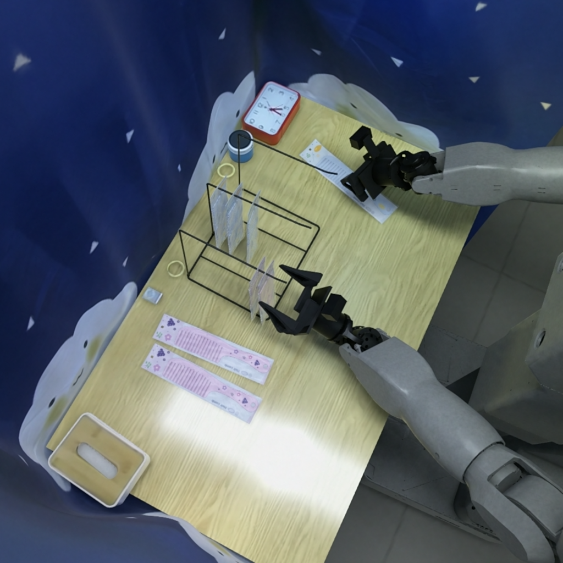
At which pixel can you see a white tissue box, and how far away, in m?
[127,489], 1.179 m

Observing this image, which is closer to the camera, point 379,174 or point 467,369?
point 379,174

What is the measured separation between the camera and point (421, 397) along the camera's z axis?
103.6 centimetres

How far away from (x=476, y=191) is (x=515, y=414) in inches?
16.09

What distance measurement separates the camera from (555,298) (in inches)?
33.10

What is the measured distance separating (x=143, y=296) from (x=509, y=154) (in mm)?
797

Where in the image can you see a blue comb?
(235, 218)

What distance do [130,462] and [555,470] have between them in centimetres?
102.9

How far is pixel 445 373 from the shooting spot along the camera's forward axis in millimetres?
1813

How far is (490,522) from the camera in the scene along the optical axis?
3.029 feet

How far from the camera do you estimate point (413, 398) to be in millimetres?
1042

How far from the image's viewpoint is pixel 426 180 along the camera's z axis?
1.14 meters

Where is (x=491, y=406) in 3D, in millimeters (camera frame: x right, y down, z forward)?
(388, 230, 1133)

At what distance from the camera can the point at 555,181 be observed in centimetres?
107.7

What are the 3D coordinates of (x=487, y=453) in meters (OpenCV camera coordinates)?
(0.319, 0.267, 0.950)

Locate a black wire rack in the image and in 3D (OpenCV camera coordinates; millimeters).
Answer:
[213,234], at (-156, -107, 1400)

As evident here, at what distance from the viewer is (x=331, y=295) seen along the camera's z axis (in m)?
1.08

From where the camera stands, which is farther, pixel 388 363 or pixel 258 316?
pixel 258 316

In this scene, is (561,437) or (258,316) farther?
(258,316)

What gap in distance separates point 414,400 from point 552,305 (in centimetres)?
30.0

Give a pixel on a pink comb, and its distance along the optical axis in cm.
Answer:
(175, 374), 129.7 cm

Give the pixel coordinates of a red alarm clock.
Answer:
(264,115)
